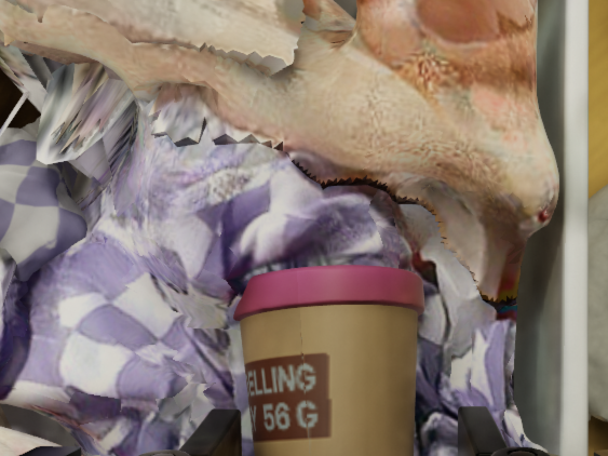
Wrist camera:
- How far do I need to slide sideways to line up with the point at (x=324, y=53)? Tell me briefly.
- Probably 0.007 m left.
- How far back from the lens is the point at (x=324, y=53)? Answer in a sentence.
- That's 0.213 m.
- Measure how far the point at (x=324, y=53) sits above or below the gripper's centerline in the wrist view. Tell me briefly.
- Around 0.100 m up, I think.
